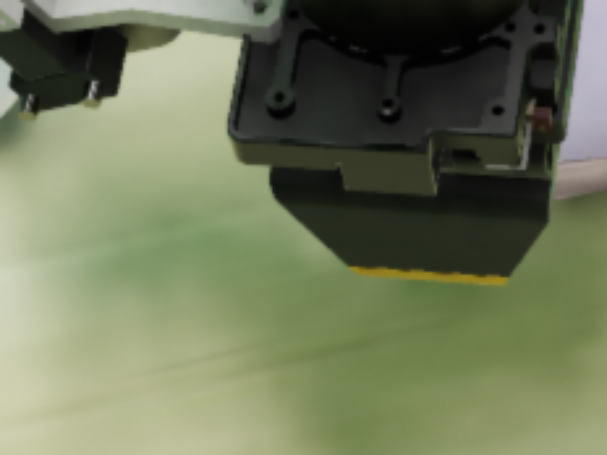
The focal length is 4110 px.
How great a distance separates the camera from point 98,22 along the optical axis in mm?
861

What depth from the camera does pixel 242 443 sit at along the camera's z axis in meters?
0.94

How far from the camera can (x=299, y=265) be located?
97.0 cm

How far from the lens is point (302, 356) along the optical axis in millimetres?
951

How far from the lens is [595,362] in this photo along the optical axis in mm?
942

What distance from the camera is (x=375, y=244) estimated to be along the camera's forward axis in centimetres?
89.0

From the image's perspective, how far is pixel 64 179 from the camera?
99.5 cm
